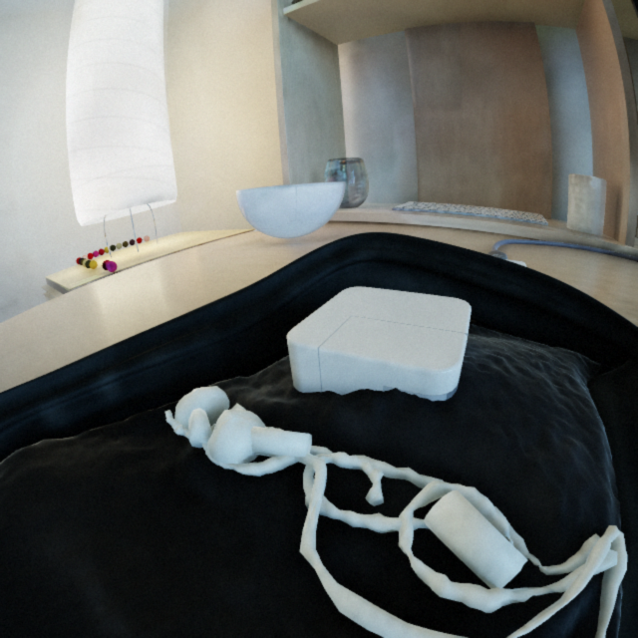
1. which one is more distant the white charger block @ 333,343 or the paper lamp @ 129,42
the paper lamp
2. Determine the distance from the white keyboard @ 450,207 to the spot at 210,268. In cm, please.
42 cm
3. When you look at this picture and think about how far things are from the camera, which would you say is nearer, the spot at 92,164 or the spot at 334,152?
the spot at 92,164
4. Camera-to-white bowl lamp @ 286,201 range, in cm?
35 cm
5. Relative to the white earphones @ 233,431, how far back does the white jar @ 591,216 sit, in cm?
27 cm
